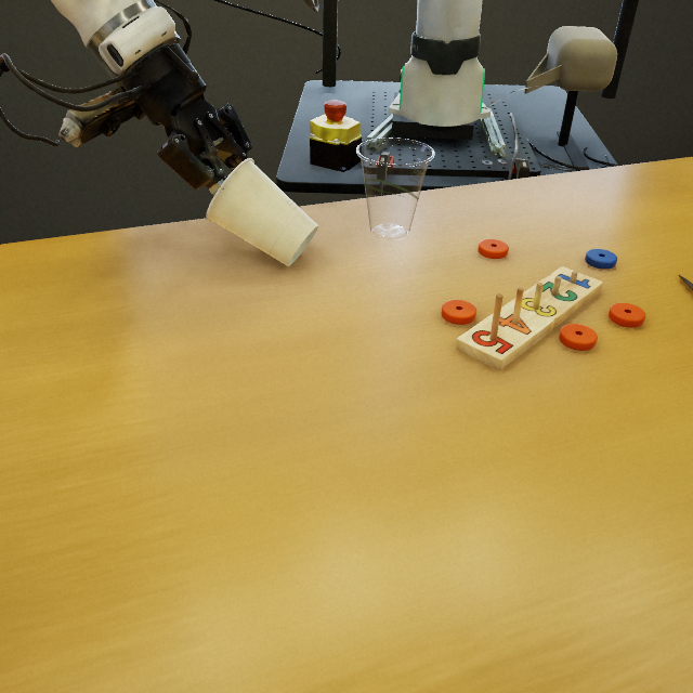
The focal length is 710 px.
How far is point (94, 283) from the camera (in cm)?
80.3
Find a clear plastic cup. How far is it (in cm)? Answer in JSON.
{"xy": [397, 156], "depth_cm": 91.1}
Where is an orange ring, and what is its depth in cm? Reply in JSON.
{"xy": [500, 252], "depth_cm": 87.2}
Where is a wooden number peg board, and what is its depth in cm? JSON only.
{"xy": [536, 313], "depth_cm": 75.3}
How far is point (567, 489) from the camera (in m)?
0.563
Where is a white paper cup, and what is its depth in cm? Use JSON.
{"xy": [274, 223], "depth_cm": 80.0}
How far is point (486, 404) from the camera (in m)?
0.647
